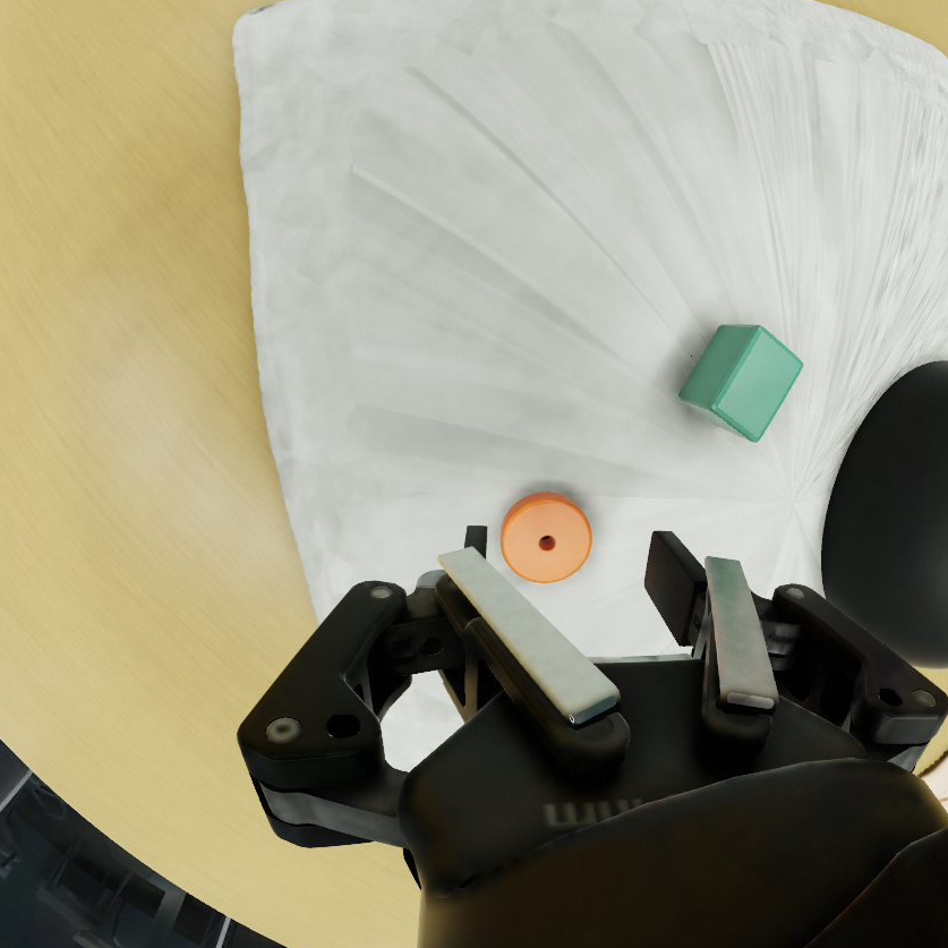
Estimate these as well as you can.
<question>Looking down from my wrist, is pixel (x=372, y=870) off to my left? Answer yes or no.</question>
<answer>yes</answer>
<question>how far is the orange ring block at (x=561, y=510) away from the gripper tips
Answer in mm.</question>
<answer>24 millimeters, roughly.</answer>
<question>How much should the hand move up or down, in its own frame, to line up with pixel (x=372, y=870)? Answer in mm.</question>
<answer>The gripper should go 271 millimeters down.</answer>
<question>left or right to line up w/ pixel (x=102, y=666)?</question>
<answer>The answer is left.</answer>
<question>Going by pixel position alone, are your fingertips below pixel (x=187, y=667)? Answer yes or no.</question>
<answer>No.</answer>
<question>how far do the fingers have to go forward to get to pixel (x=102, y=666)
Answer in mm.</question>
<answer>About 35 millimeters, forward only.</answer>
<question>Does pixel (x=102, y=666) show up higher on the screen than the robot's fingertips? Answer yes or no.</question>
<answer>No.</answer>
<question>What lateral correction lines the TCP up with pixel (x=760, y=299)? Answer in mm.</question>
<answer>I'd say 83 millimeters right.</answer>
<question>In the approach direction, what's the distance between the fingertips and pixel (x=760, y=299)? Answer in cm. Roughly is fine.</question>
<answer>About 4 centimeters along the axis.</answer>
